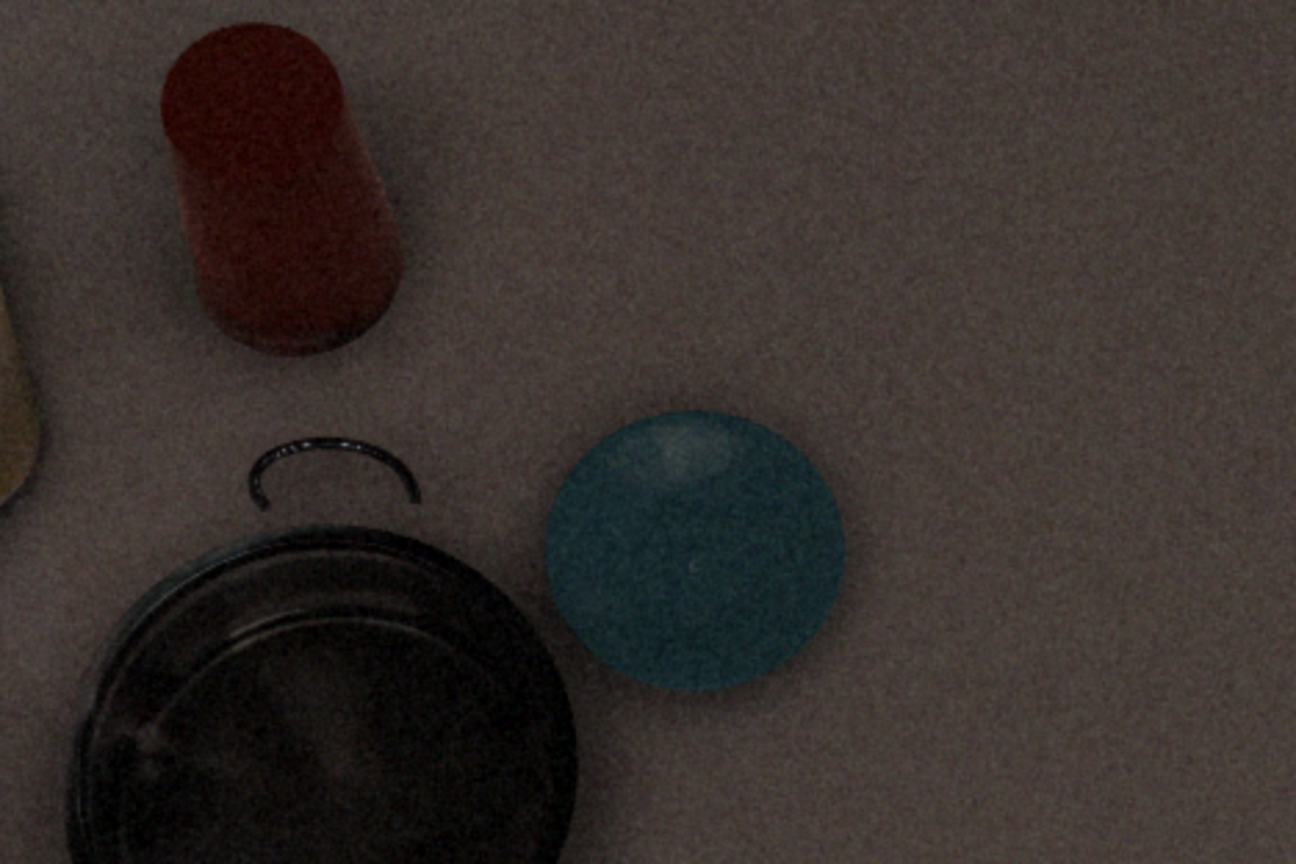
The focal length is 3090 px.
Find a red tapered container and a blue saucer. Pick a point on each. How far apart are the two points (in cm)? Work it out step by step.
Red tapered container: at (306, 275), depth: about 60.7 cm
Blue saucer: at (641, 524), depth: about 62.4 cm
Offset across the image: about 8.1 cm
Depth offset = 62.4 - 60.7 = 1.7 cm
Straight-line distance = sqrt(offset across the image^2 + depth offset^2) = sqrt(8.1^2 + 1.7^2) = 8.3 cm
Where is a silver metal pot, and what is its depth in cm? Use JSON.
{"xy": [416, 726], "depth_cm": 61.0}
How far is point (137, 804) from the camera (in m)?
0.60
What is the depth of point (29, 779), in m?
0.61
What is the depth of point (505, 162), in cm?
64.9
